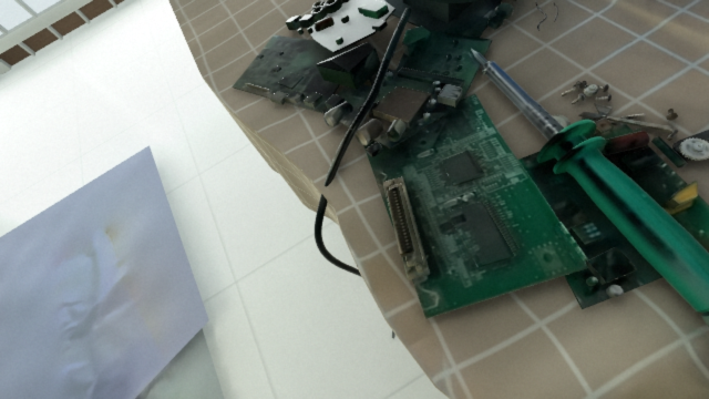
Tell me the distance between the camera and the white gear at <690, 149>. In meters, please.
0.210
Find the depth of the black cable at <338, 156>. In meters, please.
0.271
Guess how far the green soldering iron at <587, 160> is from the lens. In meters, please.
0.212
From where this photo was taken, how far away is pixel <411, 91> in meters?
0.280
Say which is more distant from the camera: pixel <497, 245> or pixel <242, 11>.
pixel <242, 11>
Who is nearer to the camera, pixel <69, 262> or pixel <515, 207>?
pixel <515, 207>
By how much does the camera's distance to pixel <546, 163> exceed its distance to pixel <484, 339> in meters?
0.038
